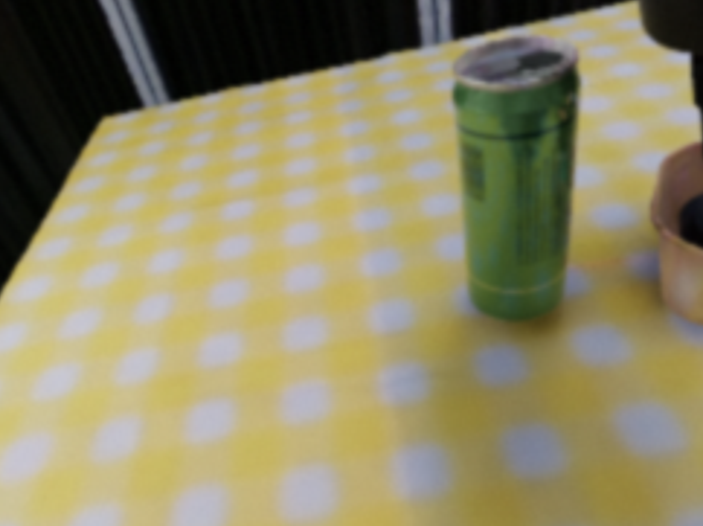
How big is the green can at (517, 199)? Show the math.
Real span ≈ 14.9 cm
Edges: (517, 38), (517, 322)
Span in the image = 322 − 38 = 284 px
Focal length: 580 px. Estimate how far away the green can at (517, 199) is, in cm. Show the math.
Distance = focal length × real span ÷ span in the image = 580 × 14.9 ÷ 284 = 30.4 cm
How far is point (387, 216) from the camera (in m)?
0.446
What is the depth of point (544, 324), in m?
0.333
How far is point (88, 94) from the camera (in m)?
0.903
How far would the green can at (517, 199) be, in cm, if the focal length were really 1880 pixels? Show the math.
Distance = focal length × real span ÷ span in the image = 1880 × 14.9 ÷ 284 = 98.6 cm
